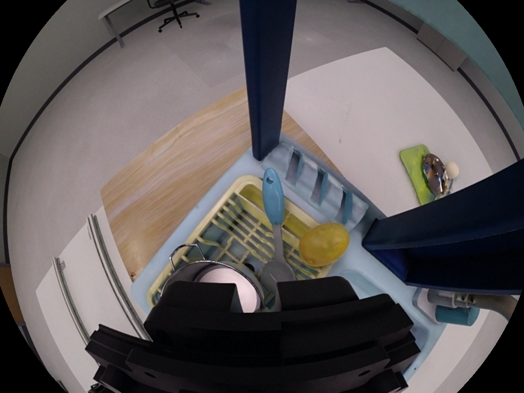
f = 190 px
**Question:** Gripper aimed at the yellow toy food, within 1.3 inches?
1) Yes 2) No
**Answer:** 2) No

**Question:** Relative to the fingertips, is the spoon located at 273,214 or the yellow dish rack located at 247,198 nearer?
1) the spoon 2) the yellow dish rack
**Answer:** 1) the spoon

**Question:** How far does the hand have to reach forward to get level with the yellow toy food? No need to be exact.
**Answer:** 1 inch

